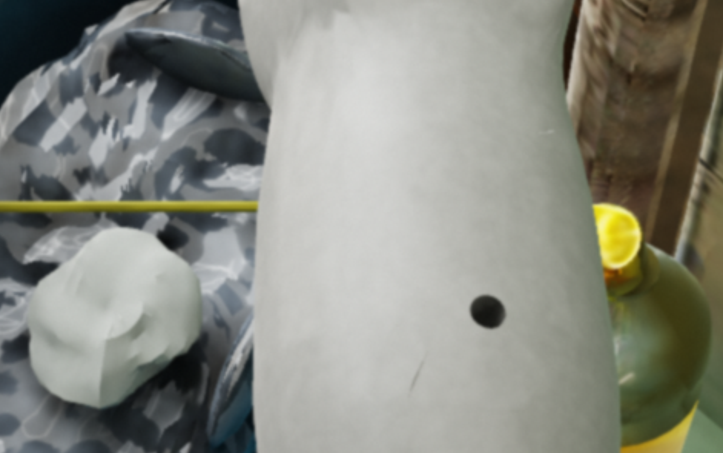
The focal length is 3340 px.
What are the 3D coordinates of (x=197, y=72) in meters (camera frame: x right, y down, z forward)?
(-0.063, -0.059, 1.276)

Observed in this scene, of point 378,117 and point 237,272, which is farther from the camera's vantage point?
point 237,272

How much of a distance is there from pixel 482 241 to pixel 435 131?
0.125ft

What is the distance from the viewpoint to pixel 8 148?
1281mm

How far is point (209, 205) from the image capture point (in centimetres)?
125.9

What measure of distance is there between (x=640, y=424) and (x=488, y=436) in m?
0.573

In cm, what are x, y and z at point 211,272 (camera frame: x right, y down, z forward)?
(-5.7, 1.7, 126.0)

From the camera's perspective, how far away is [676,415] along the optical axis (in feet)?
4.887

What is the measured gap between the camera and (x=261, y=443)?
0.954m

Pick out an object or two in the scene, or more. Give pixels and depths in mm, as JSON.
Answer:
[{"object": "crumpled white paper", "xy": [92, 355], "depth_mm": 1217}, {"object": "drinking straw", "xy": [212, 208], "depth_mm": 1259}]

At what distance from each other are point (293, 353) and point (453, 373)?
50 millimetres

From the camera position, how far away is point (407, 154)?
37.53 inches

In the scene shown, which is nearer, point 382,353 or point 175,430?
point 382,353

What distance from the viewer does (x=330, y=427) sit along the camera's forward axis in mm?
924

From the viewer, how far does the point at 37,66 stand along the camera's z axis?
4.440 ft

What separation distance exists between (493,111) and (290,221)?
2.62 inches

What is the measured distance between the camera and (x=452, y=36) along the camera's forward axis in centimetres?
97.9
